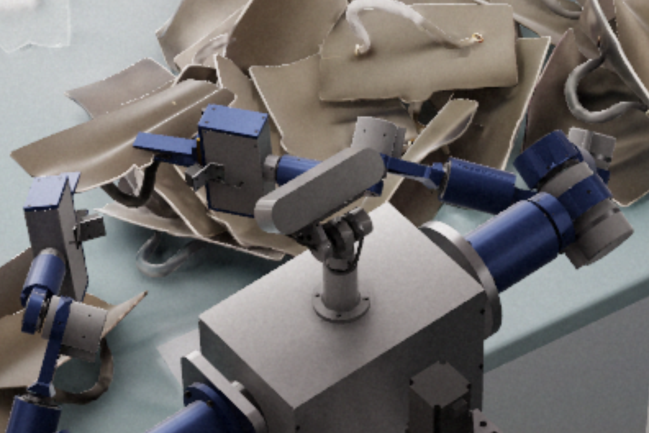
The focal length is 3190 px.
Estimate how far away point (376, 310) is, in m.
3.646
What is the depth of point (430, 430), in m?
3.563
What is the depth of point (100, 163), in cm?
419.1
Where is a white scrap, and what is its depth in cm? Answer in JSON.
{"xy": [43, 23], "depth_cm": 483.9}
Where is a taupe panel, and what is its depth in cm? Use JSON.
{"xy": [149, 79], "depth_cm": 469.6}
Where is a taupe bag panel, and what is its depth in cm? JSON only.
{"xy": [105, 163], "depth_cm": 418.8}
